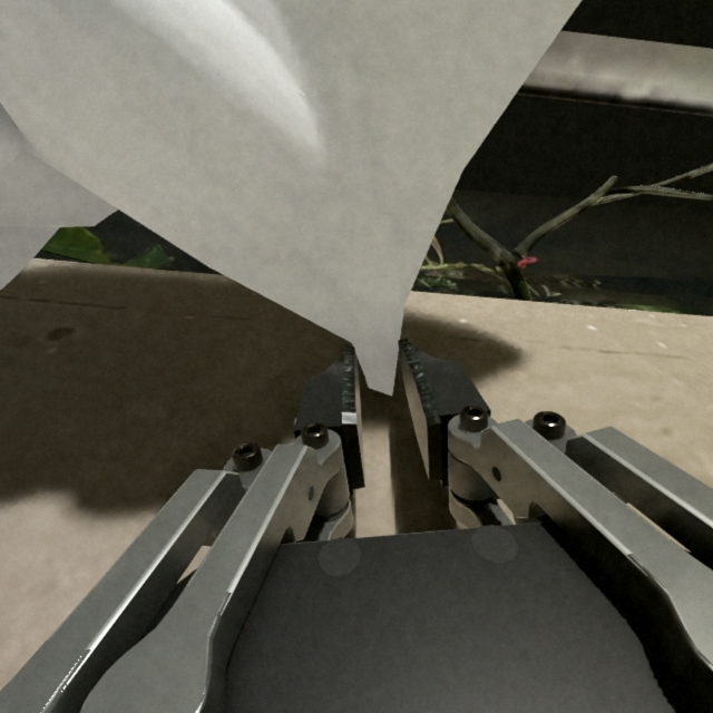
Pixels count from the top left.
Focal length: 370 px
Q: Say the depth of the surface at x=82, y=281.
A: 20.1 centimetres.
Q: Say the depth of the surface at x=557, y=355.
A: 17.6 centimetres.
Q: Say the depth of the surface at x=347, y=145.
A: 9.8 centimetres.
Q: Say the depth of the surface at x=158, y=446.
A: 12.1 centimetres.
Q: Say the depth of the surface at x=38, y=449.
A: 11.7 centimetres.
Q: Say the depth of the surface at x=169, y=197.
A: 8.1 centimetres.
